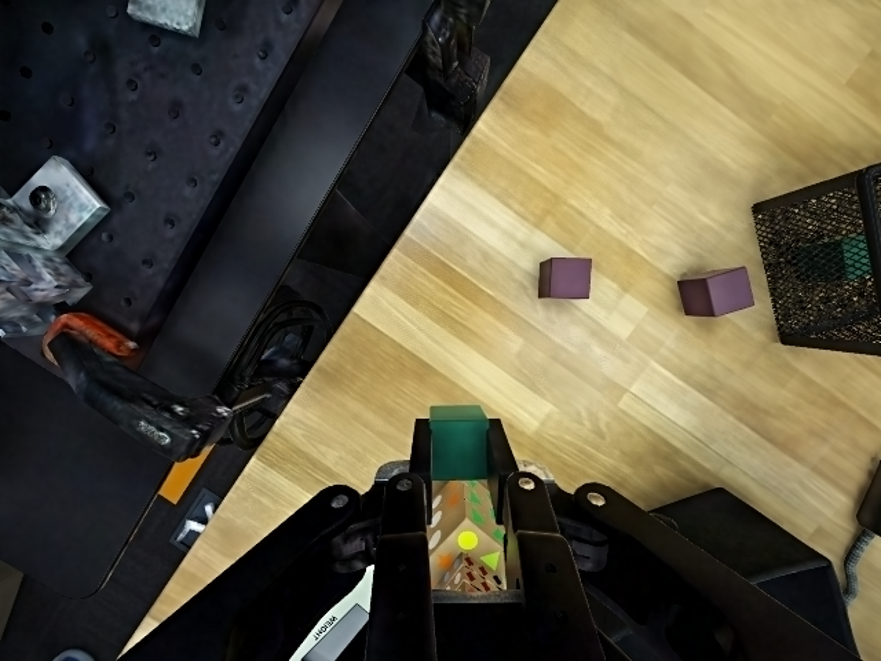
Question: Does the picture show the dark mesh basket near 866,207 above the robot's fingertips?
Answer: yes

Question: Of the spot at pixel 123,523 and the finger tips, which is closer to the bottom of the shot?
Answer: the spot at pixel 123,523

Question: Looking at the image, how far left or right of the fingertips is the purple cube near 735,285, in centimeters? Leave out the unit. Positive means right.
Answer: +17.5

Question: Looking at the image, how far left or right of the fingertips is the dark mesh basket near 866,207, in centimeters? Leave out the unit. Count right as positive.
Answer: +20.6

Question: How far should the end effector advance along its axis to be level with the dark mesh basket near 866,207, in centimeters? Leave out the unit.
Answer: 4.3

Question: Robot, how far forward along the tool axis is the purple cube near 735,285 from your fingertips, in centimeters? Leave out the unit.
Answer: 7.0

